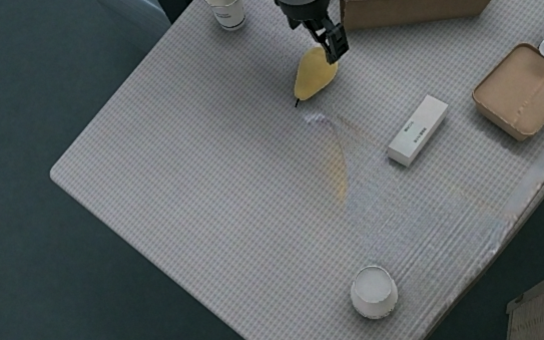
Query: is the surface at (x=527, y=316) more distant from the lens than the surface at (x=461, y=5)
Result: Yes.
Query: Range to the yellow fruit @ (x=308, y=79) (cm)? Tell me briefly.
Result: Depth: 100.9 cm.
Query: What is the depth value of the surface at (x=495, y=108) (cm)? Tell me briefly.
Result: I'd estimate 92.9 cm.
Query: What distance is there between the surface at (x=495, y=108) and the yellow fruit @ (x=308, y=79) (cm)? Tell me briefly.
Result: It's about 30.7 cm.
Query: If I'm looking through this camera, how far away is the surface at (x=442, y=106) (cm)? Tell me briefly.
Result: Roughly 95.3 cm.
